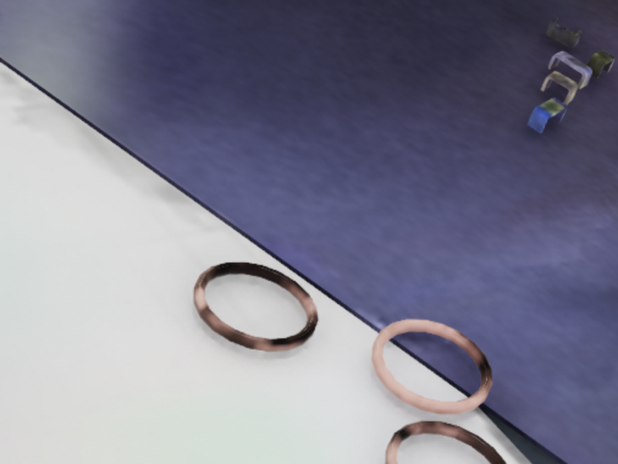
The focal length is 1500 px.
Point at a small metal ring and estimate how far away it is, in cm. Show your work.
Pixel: (220, 268)
Opposite edges: (195, 284), (314, 328)
Size in the image = sqrt((314 - 195)^2 + (328 - 284)^2) = 127 px
Physical size: about 2.3 cm
Depth = focal length * physical size / size in the image = 1500 * 2.3 / 127 = 27.2 cm
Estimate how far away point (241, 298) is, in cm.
28.5
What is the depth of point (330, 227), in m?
0.313
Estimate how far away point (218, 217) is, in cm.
30.3
